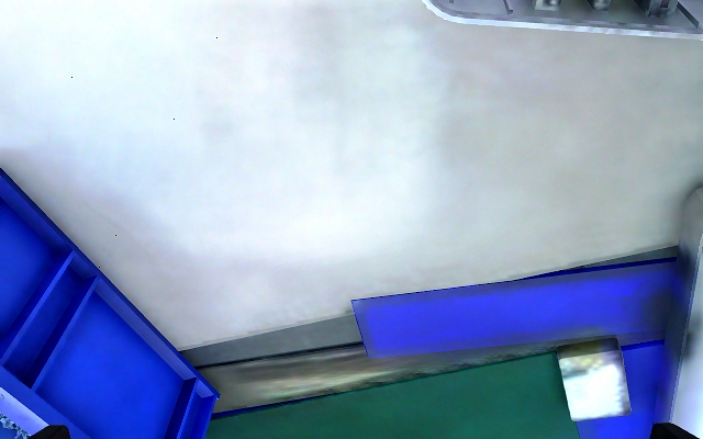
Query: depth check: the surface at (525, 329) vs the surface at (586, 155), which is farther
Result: the surface at (525, 329)
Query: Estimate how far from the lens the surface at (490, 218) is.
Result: 24.4 centimeters
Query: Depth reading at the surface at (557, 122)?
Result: 21.6 centimeters
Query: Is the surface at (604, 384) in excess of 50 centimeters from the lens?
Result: no
